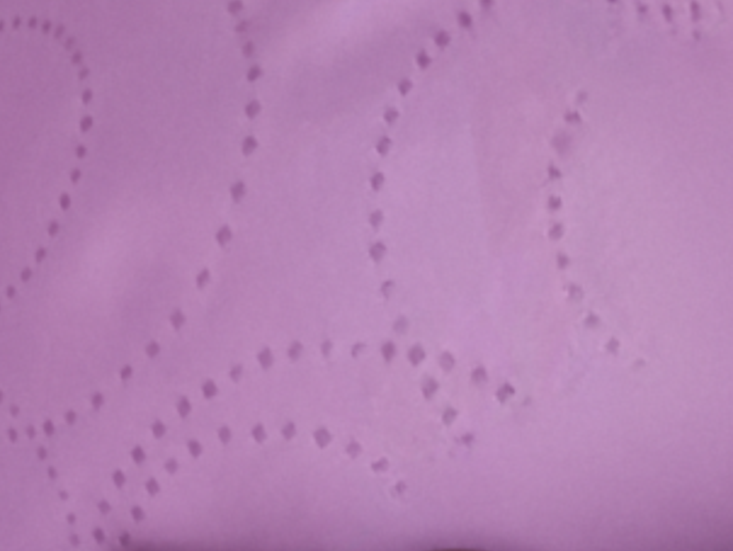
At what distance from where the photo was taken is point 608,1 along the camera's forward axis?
0.148 metres

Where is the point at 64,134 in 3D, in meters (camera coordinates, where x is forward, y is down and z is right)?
(0.172, -0.046, -0.095)

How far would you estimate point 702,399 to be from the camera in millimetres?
137

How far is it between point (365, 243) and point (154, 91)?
0.261 feet

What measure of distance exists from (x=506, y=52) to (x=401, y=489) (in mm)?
118

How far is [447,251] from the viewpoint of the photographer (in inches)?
5.91

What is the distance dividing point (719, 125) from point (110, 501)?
8.00 inches

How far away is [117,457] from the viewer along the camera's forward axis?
16.1 centimetres

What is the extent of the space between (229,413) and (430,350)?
0.056 metres

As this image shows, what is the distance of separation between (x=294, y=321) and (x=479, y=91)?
7.6 cm

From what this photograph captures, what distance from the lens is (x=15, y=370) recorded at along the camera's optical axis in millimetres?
169

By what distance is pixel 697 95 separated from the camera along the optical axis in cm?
14.3

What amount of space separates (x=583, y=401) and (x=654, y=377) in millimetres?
20

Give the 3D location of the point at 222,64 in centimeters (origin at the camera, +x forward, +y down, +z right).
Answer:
(16.4, -6.0, -4.2)

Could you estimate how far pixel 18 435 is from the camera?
168 millimetres

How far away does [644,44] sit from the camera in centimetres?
14.6

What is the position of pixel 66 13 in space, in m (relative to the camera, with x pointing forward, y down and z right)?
(0.176, -0.089, -0.102)

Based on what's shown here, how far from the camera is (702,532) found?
13.4 cm
